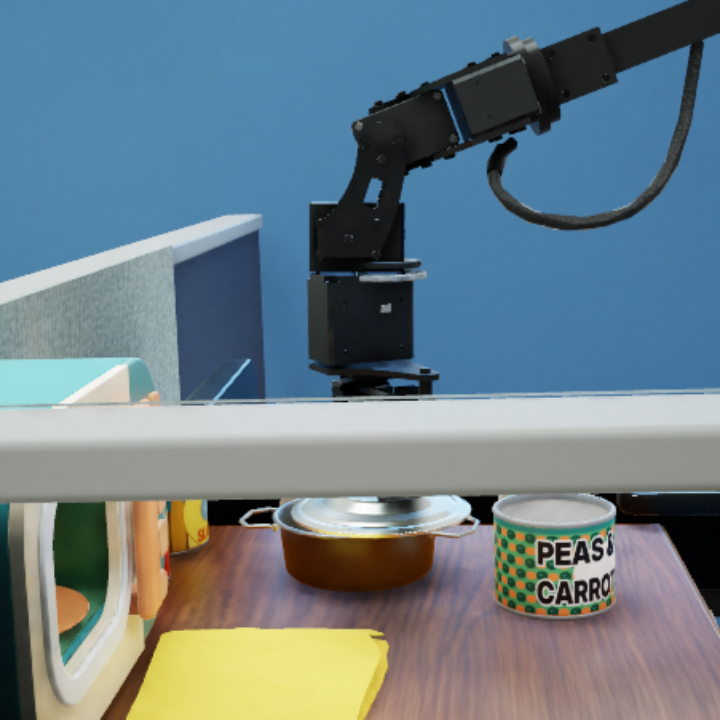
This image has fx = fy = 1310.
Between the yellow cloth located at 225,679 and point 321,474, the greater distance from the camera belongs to the yellow cloth located at 225,679.
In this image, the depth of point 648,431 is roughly 15 inches.
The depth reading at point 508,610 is 27 inches.
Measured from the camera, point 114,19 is 73 inches away.
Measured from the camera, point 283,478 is 16 inches away.
